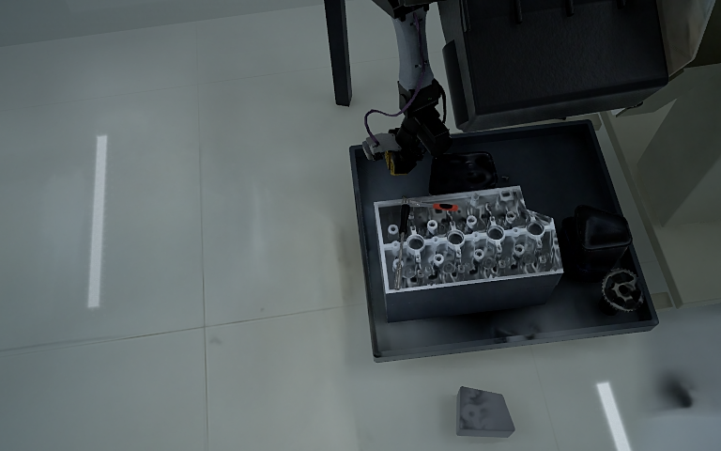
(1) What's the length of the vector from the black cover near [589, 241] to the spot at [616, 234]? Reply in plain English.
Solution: approx 7 cm
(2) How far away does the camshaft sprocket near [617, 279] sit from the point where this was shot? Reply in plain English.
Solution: Its depth is about 145 cm.
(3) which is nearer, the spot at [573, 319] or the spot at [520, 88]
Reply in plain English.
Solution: I'd say the spot at [520, 88].
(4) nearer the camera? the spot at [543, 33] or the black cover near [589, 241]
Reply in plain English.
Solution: The spot at [543, 33], it seems.
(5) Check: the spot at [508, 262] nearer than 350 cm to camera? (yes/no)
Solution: yes
